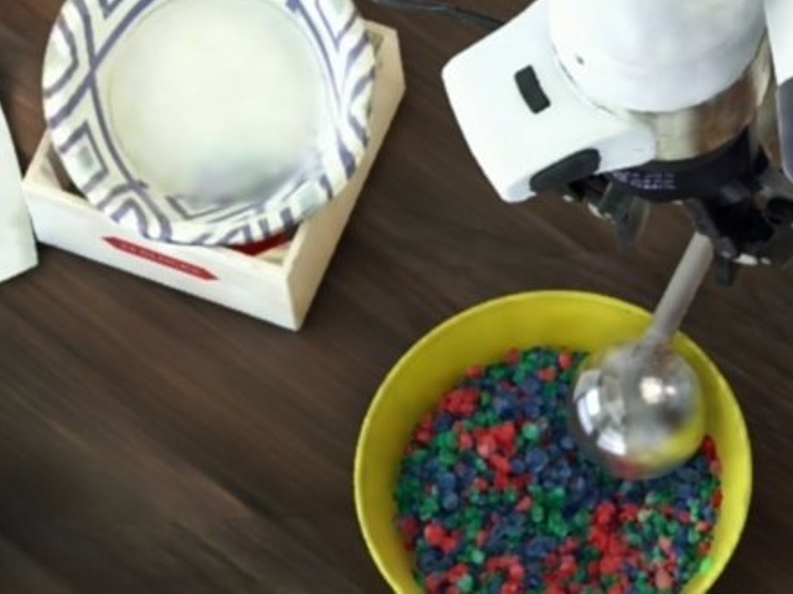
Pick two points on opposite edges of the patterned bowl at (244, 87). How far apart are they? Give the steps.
Physical size ≈ 15.1 cm
Edges: (43, 83), (374, 83)
Size in the image = 374 - 43 = 331 px
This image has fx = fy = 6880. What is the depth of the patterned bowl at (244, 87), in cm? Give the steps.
Distance = focal length * physical size / size in the image = 6880 * 15.1 / 331 = 313.9 cm
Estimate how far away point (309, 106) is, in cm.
314.7
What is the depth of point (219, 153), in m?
3.148
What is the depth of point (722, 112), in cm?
278.7
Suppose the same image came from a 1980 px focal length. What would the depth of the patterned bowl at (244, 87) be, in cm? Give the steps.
Distance = focal length * physical size / size in the image = 1980 * 15.1 / 331 = 90.3 cm
